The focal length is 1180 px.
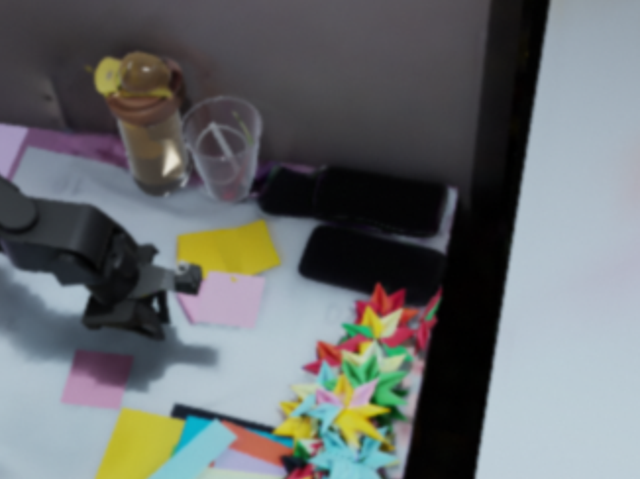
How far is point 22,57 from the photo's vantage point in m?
1.515

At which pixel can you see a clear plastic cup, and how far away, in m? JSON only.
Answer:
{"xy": [236, 175], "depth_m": 1.477}

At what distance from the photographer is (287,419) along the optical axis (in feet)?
4.415

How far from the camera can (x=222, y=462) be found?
132.6cm

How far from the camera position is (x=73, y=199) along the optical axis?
1.561 meters

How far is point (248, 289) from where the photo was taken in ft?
4.784

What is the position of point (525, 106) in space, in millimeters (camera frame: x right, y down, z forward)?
(445, -287, 2566)

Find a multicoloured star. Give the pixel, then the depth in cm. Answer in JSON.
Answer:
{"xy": [393, 336], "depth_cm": 138.6}

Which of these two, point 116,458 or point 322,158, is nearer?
point 116,458

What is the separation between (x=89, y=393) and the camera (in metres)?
1.393

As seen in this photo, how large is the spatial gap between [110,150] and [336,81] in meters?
0.361

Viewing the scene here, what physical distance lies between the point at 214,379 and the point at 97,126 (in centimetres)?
41.6

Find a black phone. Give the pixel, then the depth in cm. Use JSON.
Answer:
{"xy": [368, 267], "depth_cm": 146.0}

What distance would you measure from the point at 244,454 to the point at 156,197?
1.292 feet

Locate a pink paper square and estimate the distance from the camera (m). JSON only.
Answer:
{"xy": [244, 299], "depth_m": 1.452}

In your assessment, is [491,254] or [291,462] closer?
[291,462]

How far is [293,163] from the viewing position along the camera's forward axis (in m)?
1.572

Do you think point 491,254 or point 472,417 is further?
point 472,417

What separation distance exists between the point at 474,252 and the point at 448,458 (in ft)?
1.959

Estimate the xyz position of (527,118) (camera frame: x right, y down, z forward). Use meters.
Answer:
(0.446, -0.260, 2.547)

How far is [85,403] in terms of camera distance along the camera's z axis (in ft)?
4.548
